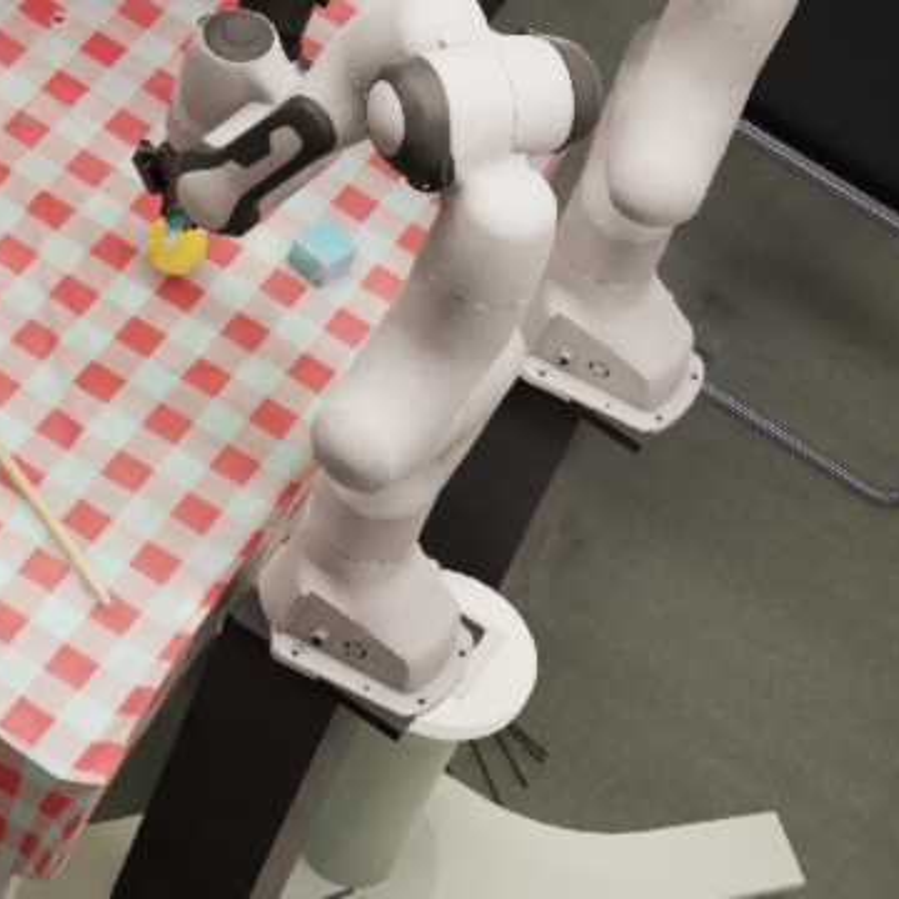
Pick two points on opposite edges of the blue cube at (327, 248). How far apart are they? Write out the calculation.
Real size ~ 6.4 cm
Endpoints: (302, 274), (344, 232)
Apparent size = sqrt((344 - 302)**2 + (274 - 232)**2) = 59 px
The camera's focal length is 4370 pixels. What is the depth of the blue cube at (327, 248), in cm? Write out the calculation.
Depth = focal length * real size / apparent size = 4370 * 6.4 / 59 = 474.0 cm
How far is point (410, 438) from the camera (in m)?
3.998
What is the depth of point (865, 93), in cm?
541.7
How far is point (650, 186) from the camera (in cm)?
431.4
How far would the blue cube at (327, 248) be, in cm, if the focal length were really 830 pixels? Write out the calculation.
Depth = focal length * real size / apparent size = 830 * 6.4 / 59 = 90.0 cm
